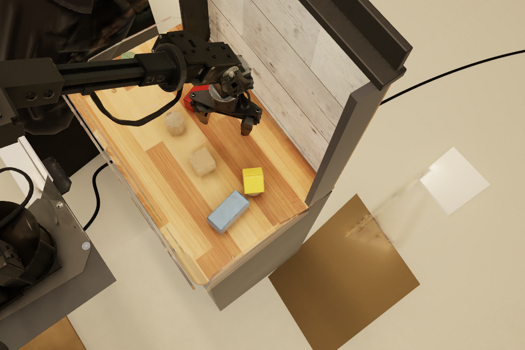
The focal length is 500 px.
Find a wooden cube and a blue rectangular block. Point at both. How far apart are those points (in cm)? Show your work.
Wooden cube: pixel (203, 161), depth: about 75.4 cm
Blue rectangular block: pixel (239, 204), depth: about 73.4 cm
Difference in the image plane: about 8.4 cm
Depth difference = 75.4 - 73.4 = 2.0 cm
Distance = sqrt(difference in the image plane^2 + depth difference^2) = sqrt(8.4^2 + 2.0^2) = 8.6 cm
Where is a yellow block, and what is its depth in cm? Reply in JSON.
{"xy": [253, 174], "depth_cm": 73.5}
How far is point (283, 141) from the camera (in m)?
0.813
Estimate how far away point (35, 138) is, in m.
1.068
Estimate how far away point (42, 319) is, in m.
0.649
